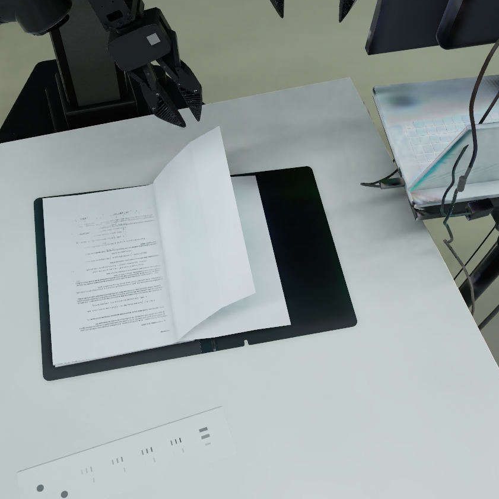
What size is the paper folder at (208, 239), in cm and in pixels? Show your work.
Physical size ≈ 49.5 cm
Edges: (37, 270), (326, 219)
Apparent size = √((326 − 37)² + (270 − 219)²) = 293 px
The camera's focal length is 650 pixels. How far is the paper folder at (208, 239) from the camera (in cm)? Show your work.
Distance from the camera = focal length × physical size ÷ apparent size = 650 × 49.5 ÷ 293 = 109.8 cm
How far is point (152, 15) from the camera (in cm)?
87.7
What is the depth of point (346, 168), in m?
1.229
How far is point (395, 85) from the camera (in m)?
1.170
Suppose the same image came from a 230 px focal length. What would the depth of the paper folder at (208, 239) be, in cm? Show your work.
Distance from the camera = focal length × physical size ÷ apparent size = 230 × 49.5 ÷ 293 = 38.9 cm
